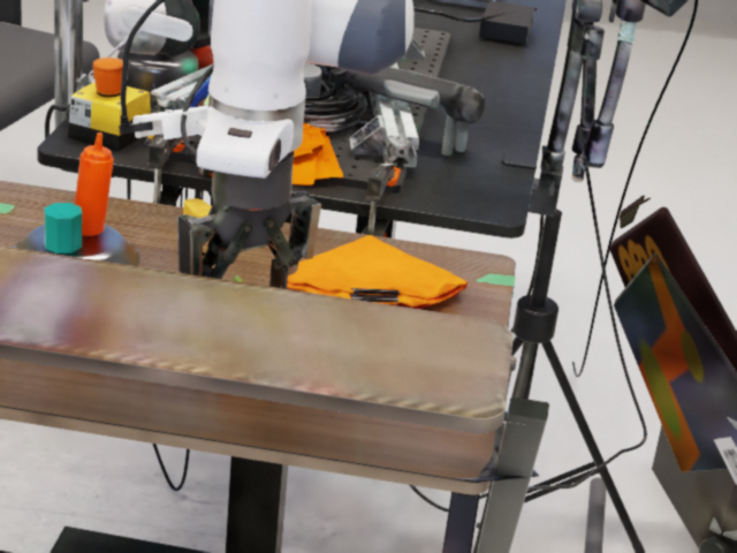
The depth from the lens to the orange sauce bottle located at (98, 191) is 157 centimetres.
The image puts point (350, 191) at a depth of 180 centimetres.
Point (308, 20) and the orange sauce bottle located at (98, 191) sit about 37 centimetres from each other.
